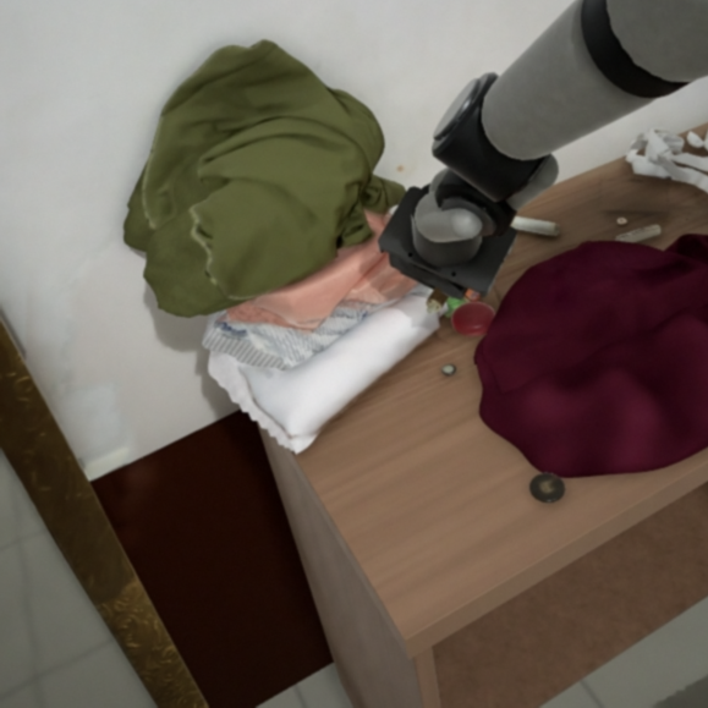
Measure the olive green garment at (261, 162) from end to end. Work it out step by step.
Actual size ≈ 27.8 cm
Endpoints: (123, 234), (368, 107)
Size in the image = sqrt((368 - 123)^2 + (234 - 107)^2) = 276 px
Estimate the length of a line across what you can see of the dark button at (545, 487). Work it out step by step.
Actual size ≈ 2.9 cm
Endpoints: (529, 487), (564, 487)
Size in the image = 564 - 529 = 35 px
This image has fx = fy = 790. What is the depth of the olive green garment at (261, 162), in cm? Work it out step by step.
Depth = focal length * actual size / size in the image = 790 * 27.8 / 276 = 79.6 cm
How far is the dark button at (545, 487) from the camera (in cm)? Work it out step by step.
Depth = focal length * actual size / size in the image = 790 * 2.9 / 35 = 65.5 cm
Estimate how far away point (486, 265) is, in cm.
64.4
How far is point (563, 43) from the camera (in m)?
0.368
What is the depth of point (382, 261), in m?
0.756
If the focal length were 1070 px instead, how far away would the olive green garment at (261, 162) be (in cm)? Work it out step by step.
Depth = focal length * actual size / size in the image = 1070 * 27.8 / 276 = 107.8 cm
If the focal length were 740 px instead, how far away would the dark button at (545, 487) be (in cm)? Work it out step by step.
Depth = focal length * actual size / size in the image = 740 * 2.9 / 35 = 61.3 cm
